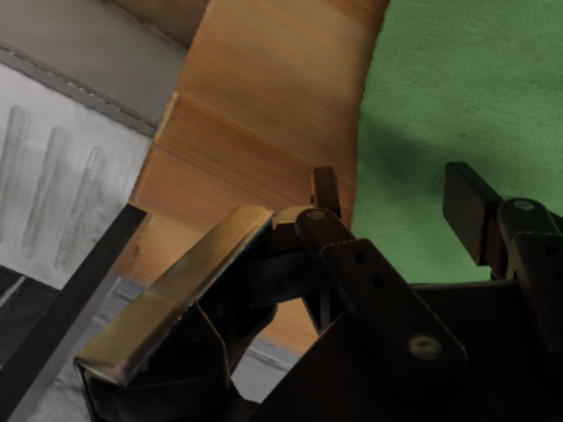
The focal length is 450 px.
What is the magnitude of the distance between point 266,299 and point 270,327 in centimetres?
13.6

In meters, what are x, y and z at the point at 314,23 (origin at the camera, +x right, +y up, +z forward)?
(0.012, 0.067, 0.156)

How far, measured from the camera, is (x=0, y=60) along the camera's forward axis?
18.5cm

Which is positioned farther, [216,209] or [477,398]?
[216,209]

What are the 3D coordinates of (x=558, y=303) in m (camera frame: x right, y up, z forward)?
(0.048, -0.016, 0.078)

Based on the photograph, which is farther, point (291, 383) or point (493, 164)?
point (493, 164)

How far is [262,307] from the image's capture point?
4.92 inches

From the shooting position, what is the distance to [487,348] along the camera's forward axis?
0.079 metres

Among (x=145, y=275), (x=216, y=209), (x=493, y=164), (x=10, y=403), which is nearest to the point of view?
(x=10, y=403)

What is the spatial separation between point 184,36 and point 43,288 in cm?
16.1

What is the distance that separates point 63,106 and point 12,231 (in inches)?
3.35

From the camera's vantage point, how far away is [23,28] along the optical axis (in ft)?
0.680

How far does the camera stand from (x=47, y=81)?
0.622ft

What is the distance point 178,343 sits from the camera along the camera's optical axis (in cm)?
8.4

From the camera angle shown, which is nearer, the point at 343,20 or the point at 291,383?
the point at 291,383

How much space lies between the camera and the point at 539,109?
156 mm

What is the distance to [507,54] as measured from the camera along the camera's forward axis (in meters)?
0.144

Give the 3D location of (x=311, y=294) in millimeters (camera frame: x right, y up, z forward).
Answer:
(9, -23, 128)

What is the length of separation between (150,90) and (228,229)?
0.448 feet

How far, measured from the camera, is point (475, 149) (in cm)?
16.6

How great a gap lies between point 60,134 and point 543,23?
0.194 m

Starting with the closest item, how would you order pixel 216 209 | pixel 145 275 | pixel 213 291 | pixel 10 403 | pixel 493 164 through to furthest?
pixel 213 291 < pixel 10 403 < pixel 493 164 < pixel 216 209 < pixel 145 275
